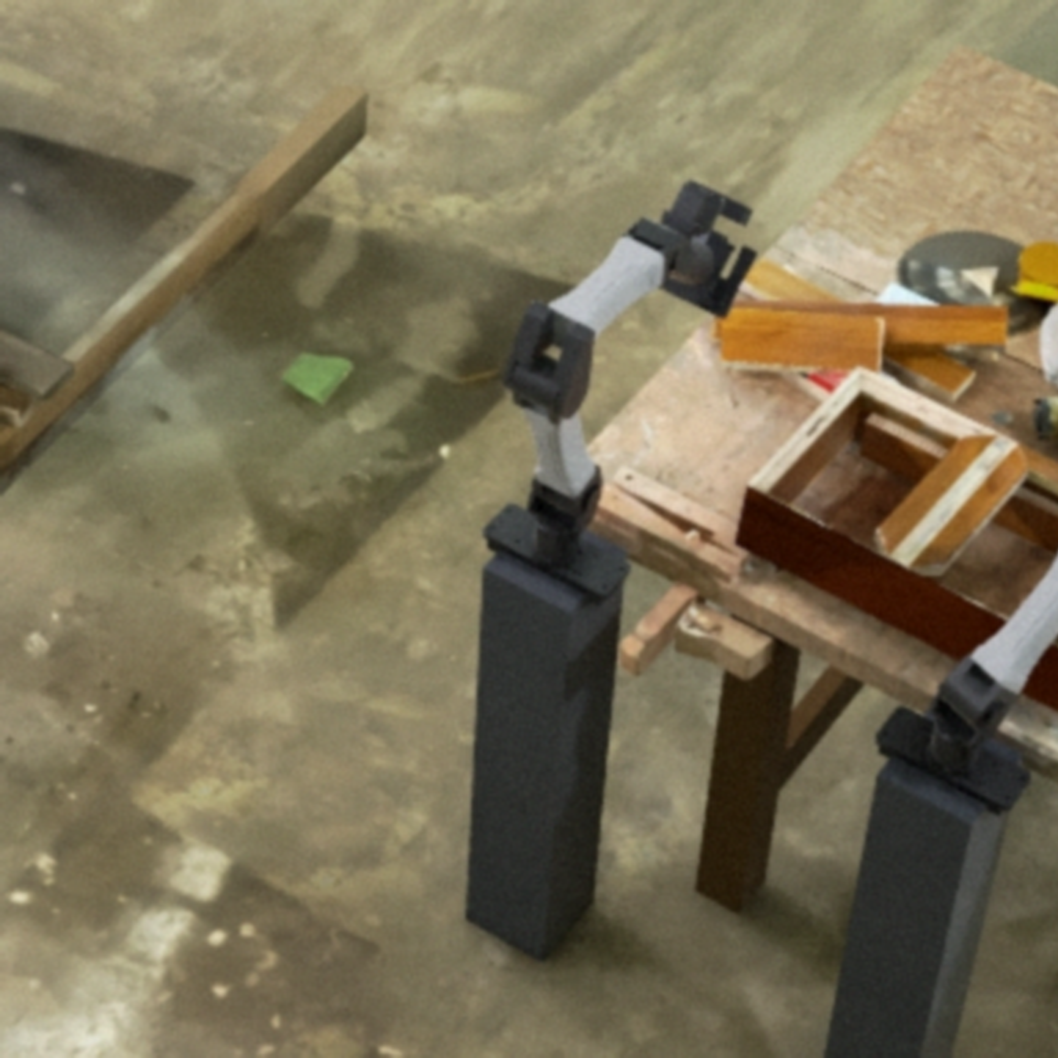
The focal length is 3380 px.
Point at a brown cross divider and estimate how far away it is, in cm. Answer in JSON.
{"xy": [951, 483], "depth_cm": 451.1}
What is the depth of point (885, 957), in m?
4.559
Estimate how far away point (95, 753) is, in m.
5.246
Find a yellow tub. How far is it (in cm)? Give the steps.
Pixel: (1056, 271)
Edge pixels: (1046, 308), (1053, 242)
Size in pixels = √((1053 − 1046)² + (308 − 242)²) = 66 px
True size ≈ 10.1 cm
Distance from the camera = focal length × true size ÷ size in pixels = 3380 × 10.1 ÷ 66 = 517.2 cm
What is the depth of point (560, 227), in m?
6.157
